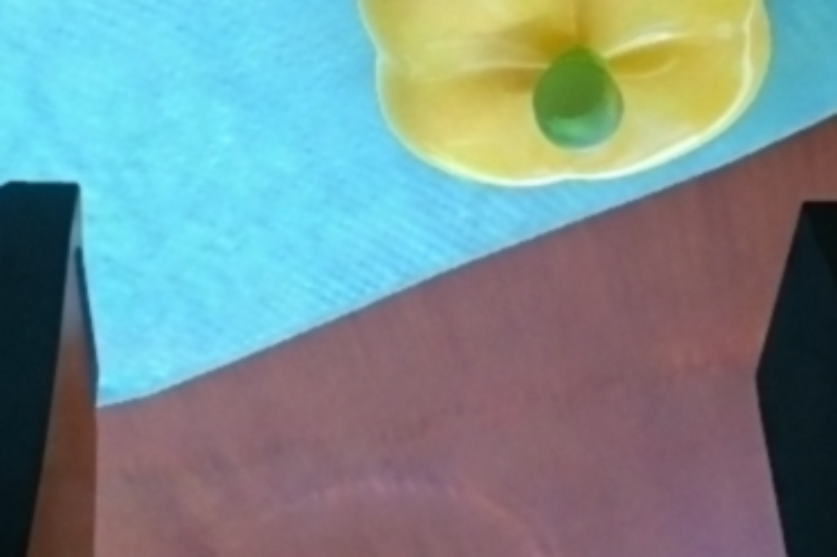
Compute the distance along the gripper's forward axis from the finger tips to the yellow bell pepper. Use a full sentence.
The approach-axis offset between the TCP and the yellow bell pepper is 0.050 metres.
Tell me if the yellow bell pepper is further right than the fingers.
Yes.
Relative to my fingertips, how far to the side is pixel (721, 406)? Use a full sentence.
The sideways correction needed to align the end effector with pixel (721, 406) is 0.068 metres right.
If the hand keeps moving straight where it points, how far until the fingertips are level with pixel (721, 406)? Use a full sentence.
In the gripper's forward direction, the gap from the tips to pixel (721, 406) measures 0.100 metres.
